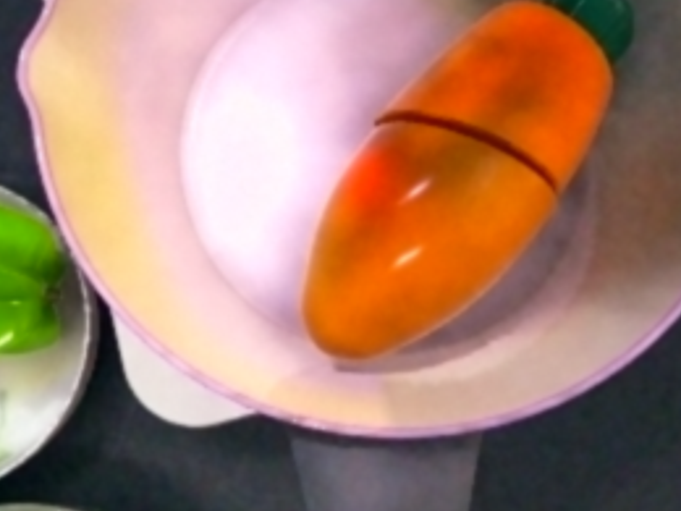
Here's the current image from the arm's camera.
depth from camera for pixel (574,32)
Measure in centimetres. Answer in a sentence.

It's roughly 9.0 cm from the lens.

depth from camera for the toy carrot at pixel (454,213)
Measure in centimetres. Answer in a sentence.

It's roughly 8.0 cm from the lens.

depth from camera for pixel (56,127)
Measure in centimetres. Answer in a sentence.

It's roughly 8.9 cm from the lens.

